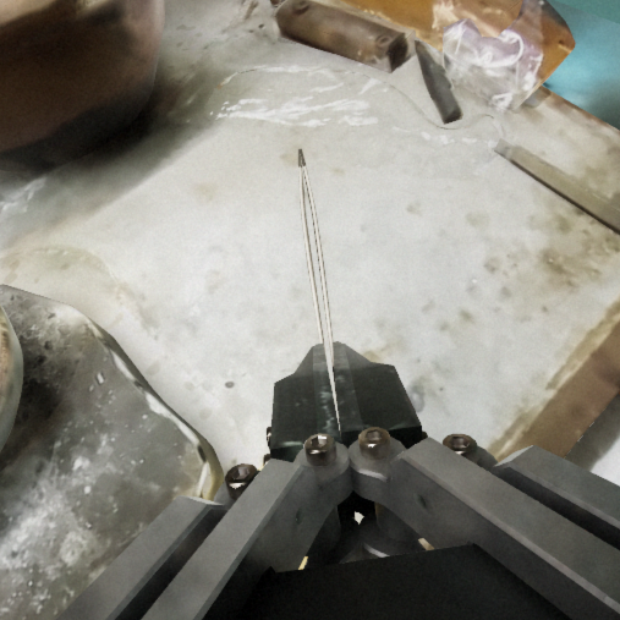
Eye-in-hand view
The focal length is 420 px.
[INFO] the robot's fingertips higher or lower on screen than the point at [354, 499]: higher
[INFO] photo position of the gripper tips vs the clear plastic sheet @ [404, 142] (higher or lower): lower
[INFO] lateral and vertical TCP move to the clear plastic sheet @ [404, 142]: 2.2 in right; 2.9 in up
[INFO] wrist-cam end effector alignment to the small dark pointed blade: 3.2 in right; 5.0 in up
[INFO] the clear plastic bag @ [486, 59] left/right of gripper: right
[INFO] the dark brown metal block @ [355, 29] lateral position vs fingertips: 1.3 in right
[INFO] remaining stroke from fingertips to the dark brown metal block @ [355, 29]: 8.0 in
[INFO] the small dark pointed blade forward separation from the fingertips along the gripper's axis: 7.5 in
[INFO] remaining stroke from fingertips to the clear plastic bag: 6.4 in
